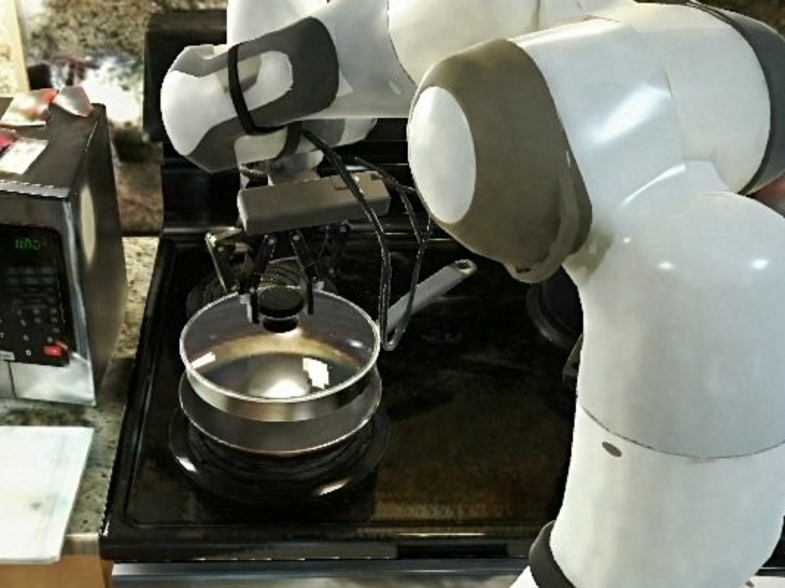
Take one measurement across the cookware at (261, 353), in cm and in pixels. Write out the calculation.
True size: about 19.9 cm
Opposite edges: (181, 353), (378, 353)
Apparent size = 378 - 181 = 197 px
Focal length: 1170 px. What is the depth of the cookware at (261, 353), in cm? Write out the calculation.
Depth = focal length * true size / apparent size = 1170 * 19.9 / 197 = 118.2 cm
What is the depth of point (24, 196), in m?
1.216
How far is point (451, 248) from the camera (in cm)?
156.4
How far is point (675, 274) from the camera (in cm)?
53.3
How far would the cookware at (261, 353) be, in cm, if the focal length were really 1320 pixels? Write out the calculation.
Depth = focal length * true size / apparent size = 1320 * 19.9 / 197 = 133.3 cm
